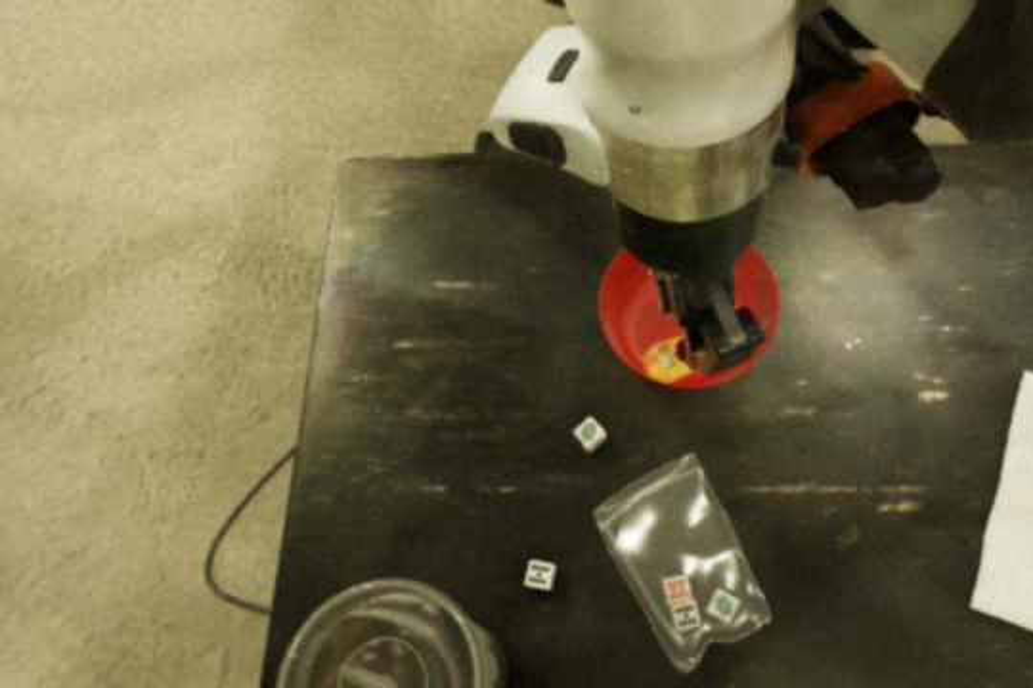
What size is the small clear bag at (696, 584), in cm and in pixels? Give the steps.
True size ≈ 11.3 cm
Opposite edges: (639, 479), (728, 642)
Size in pixels = sqrt((728 - 639)^2 + (642 - 479)^2) = 186 px
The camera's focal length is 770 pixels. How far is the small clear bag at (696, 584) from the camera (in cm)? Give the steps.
Distance from the camera = focal length * true size / size in pixels = 770 * 11.3 / 186 = 46.8 cm
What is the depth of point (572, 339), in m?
0.555
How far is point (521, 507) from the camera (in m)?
0.515
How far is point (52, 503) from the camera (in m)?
0.922
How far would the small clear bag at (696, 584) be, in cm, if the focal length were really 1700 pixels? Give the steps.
Distance from the camera = focal length * true size / size in pixels = 1700 * 11.3 / 186 = 103.3 cm
